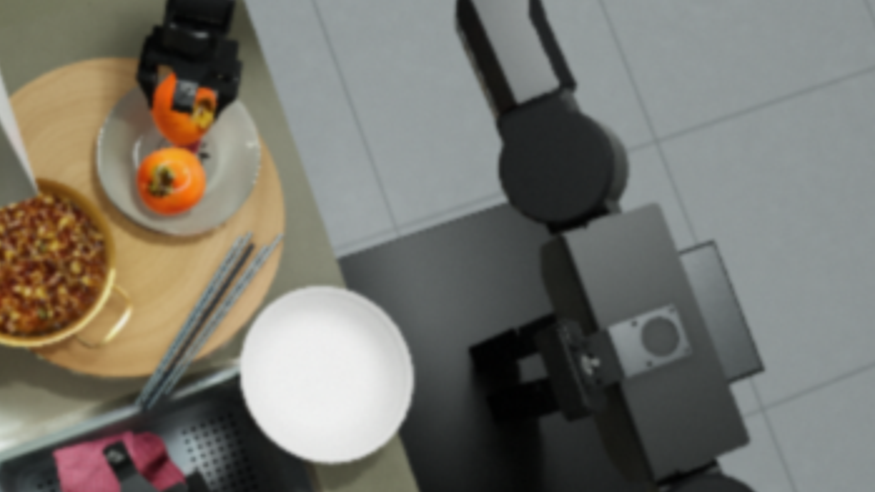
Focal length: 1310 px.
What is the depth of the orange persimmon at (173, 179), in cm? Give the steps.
Real size ≈ 8.1 cm
Edge pixels: (140, 196), (201, 165)
Apparent size = √((201 − 140)² + (196 − 165)²) = 68 px
Depth = focal length × real size ÷ apparent size = 1310 × 8.1 ÷ 68 = 156.0 cm
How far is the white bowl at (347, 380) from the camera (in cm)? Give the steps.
Real size ≈ 21.3 cm
Edge pixels: (327, 286), (327, 461)
Apparent size = 461 − 286 = 175 px
Depth = focal length × real size ÷ apparent size = 1310 × 21.3 ÷ 175 = 159.4 cm
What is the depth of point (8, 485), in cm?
161.3
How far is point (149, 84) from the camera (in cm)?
151.7
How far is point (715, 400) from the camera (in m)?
1.310
